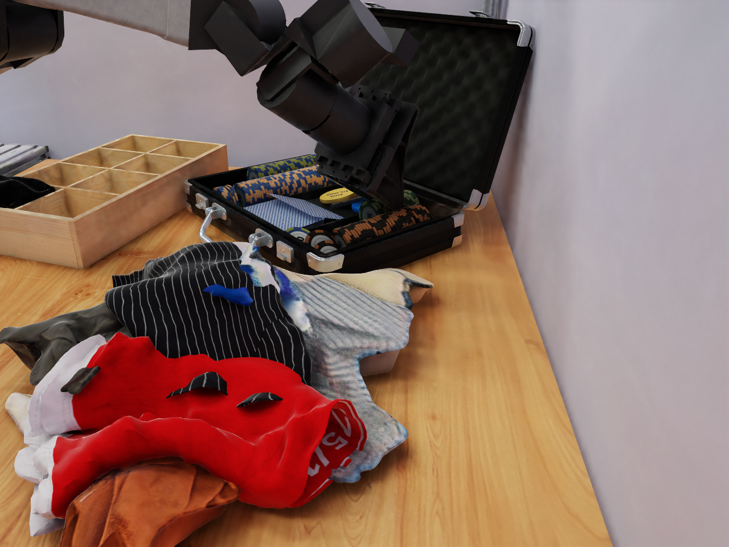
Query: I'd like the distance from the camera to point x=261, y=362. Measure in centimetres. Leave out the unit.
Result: 40.3
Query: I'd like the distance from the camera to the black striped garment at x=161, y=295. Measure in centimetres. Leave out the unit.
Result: 42.6
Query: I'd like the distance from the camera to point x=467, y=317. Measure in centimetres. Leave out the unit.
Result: 54.1
